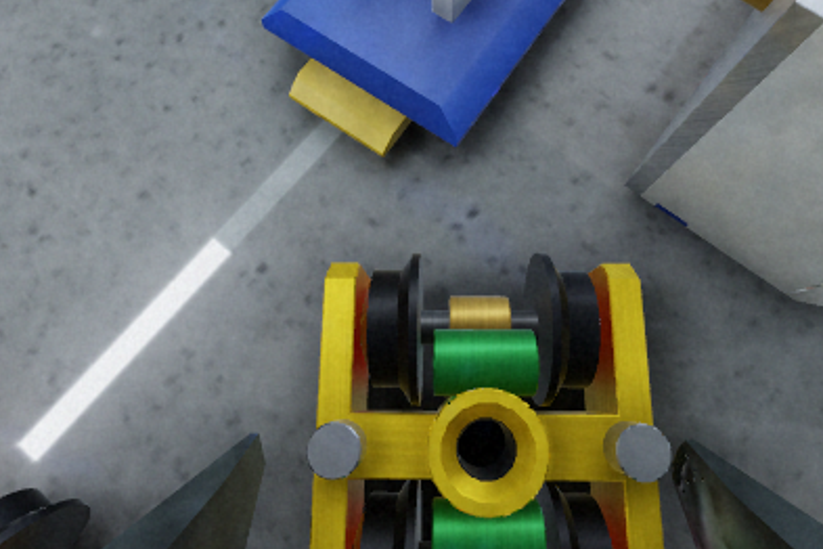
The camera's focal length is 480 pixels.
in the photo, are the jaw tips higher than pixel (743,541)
yes
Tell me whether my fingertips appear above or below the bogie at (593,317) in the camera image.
below
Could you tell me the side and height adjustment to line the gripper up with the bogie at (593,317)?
2.3 cm right; 2.4 cm up
